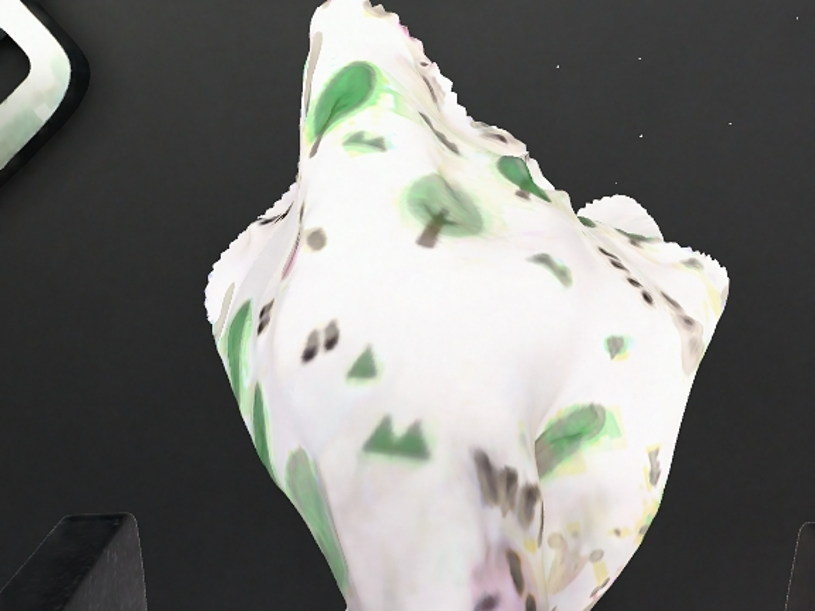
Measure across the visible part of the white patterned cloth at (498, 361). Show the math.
Actual size: about 10.1 cm
Edge pixels: (224, 251), (677, 433)
Size in the image = sqrt((677 - 224)^2 + (433 - 251)^2) = 488 px
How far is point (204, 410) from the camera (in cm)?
38.8
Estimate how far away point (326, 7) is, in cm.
14.4
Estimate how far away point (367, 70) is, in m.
0.122
